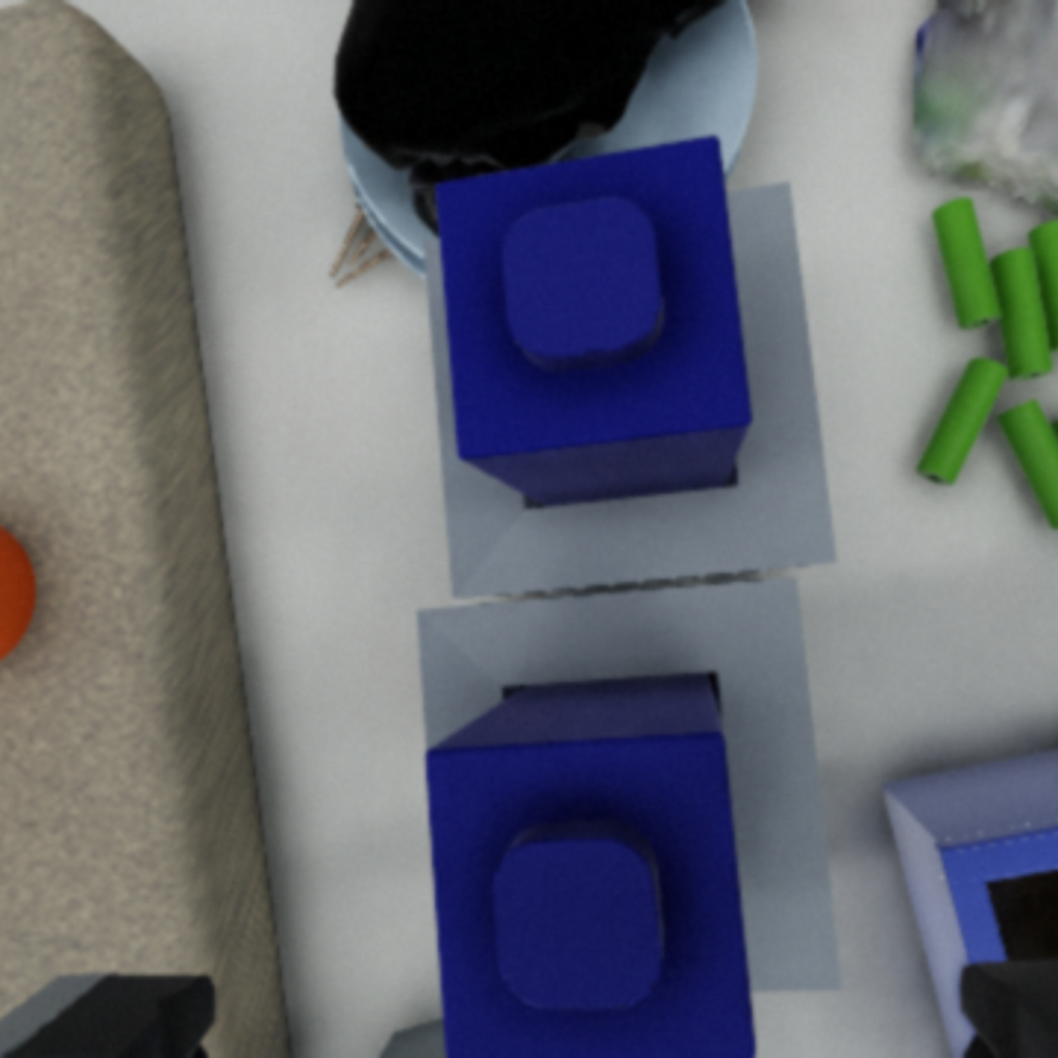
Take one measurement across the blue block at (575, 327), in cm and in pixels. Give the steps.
Physical size ≈ 4.7 cm
Edge pixels: (447, 342), (740, 309)
Size in the image = sqrt((740 - 447)^2 + (342 - 309)^2) = 295 px
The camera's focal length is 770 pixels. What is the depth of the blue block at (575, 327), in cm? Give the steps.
Depth = focal length * physical size / size in the image = 770 * 4.7 / 295 = 12.3 cm
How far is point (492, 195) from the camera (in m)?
0.128
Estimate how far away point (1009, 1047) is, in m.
0.073
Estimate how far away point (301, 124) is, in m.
0.294
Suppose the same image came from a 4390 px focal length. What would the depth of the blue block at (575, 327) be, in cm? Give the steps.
Depth = focal length * physical size / size in the image = 4390 * 4.7 / 295 = 69.9 cm
